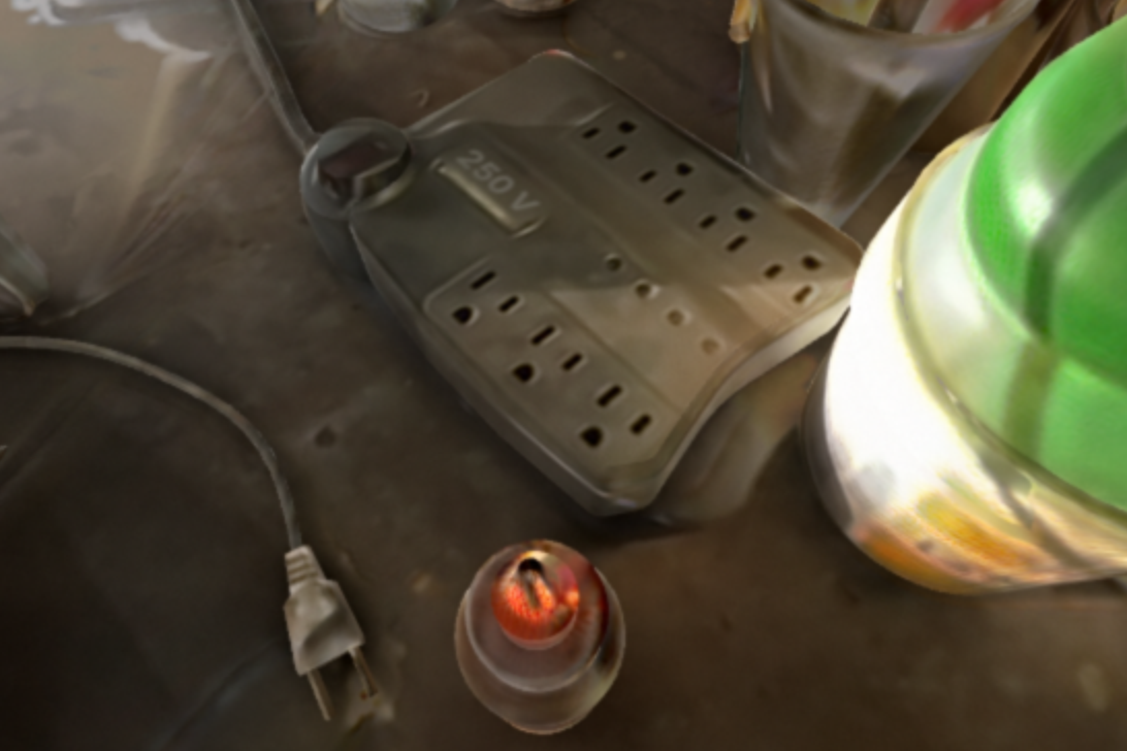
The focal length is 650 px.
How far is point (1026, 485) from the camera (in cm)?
12.3
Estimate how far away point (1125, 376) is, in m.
0.102
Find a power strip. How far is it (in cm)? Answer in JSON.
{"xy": [578, 260], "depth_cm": 20.4}
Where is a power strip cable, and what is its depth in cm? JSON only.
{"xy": [292, 104], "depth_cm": 26.6}
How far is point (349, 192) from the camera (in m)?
0.213
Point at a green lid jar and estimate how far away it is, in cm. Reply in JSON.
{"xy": [1074, 551], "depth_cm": 13.4}
